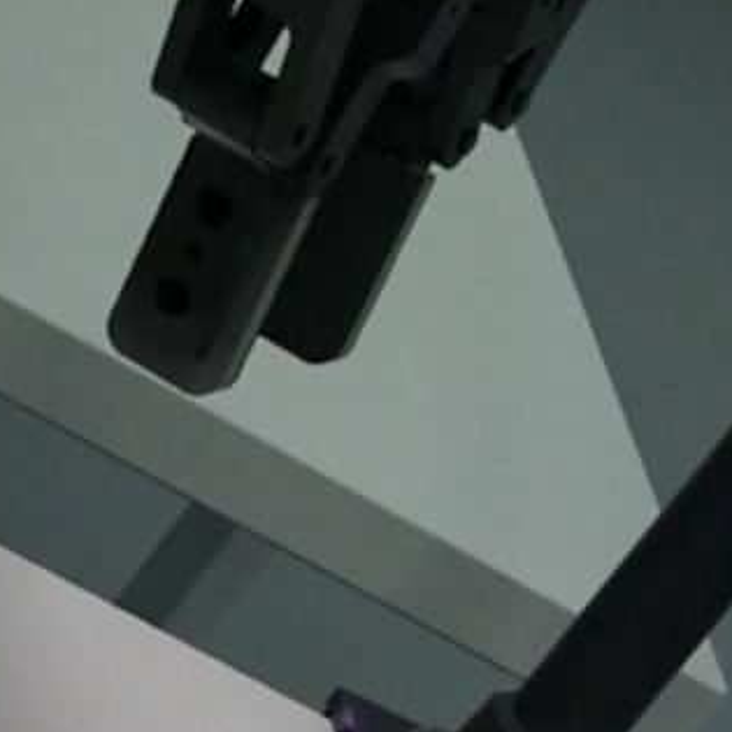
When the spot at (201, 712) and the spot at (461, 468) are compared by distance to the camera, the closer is the spot at (201, 712).
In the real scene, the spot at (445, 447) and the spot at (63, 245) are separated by 0.4 ft, point to point.
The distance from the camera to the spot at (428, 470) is 4.7 ft.
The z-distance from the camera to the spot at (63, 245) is 4.6 ft.
